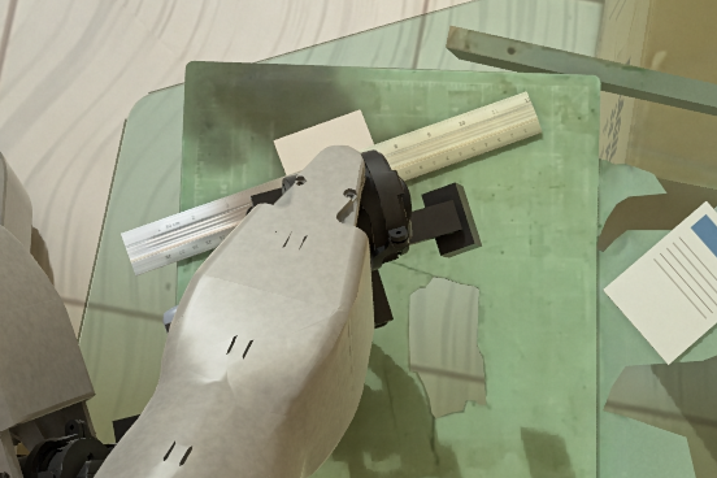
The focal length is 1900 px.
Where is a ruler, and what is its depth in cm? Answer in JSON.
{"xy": [417, 160], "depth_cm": 134.9}
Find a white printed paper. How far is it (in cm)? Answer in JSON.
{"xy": [709, 266], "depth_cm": 135.6}
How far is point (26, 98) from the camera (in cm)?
209.7
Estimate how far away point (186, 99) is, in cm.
135.1
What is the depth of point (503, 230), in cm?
135.0
